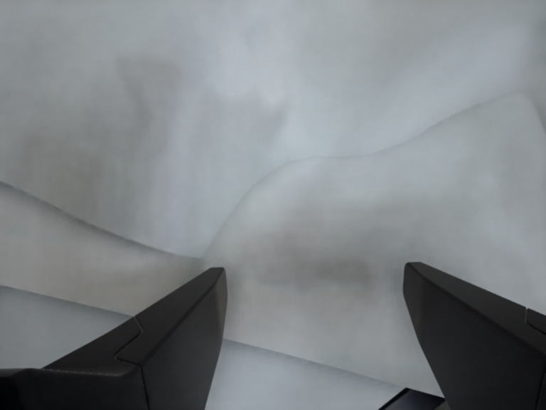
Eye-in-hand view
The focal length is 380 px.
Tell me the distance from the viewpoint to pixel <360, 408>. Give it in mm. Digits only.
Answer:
122
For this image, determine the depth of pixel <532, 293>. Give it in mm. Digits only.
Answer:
122
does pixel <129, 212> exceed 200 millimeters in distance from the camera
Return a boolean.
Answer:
False
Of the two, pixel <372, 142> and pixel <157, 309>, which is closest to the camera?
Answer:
pixel <157, 309>
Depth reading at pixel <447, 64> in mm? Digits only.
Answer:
123
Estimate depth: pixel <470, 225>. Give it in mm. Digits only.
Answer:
124
